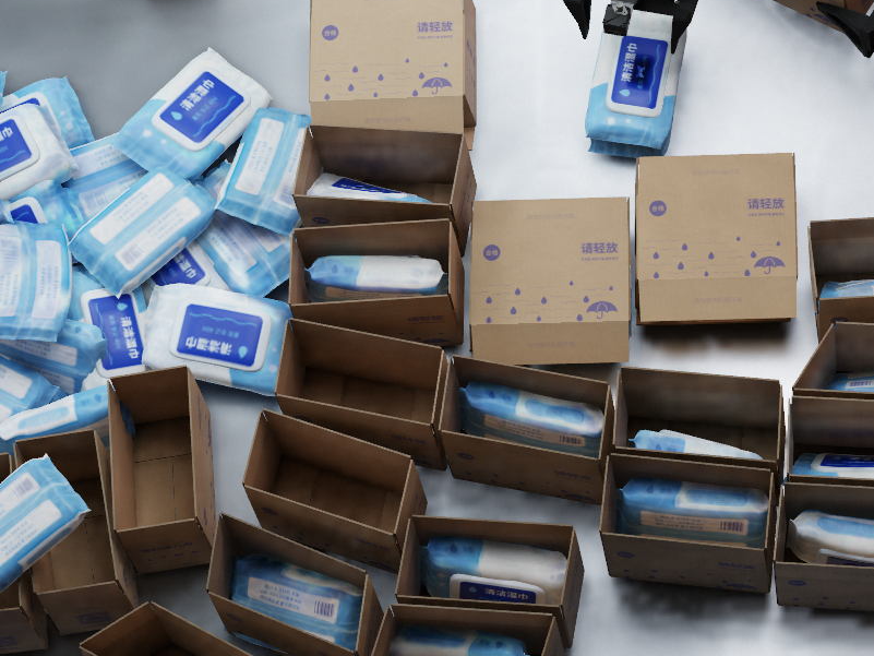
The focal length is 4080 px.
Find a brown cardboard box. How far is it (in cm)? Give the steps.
Pixel: (549, 272)
Endpoints: (549, 198), (549, 364)
Apparent span = 364 − 198 = 166 px
Physical span ≈ 18.5 cm
Depth = focal length × physical span / apparent span = 4080 × 18.5 / 166 = 454.7 cm
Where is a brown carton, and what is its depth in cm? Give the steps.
Pixel: (701, 209)
Endpoints: (713, 155), (717, 324)
Apparent span = √((717 − 713)² + (324 − 155)²) = 169 px
Physical span ≈ 19.3 cm
Depth = focal length × physical span / apparent span = 4080 × 19.3 / 169 = 465.9 cm
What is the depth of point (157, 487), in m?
4.436
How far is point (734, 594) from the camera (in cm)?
433.8
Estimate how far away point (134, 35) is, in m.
4.667
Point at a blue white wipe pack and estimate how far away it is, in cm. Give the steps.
Pixel: (210, 107)
Endpoints: (160, 89), (223, 152)
Apparent span = √((223 − 160)² + (152 − 89)²) = 89 px
Physical span ≈ 10.5 cm
Depth = focal length × physical span / apparent span = 4080 × 10.5 / 89 = 481.3 cm
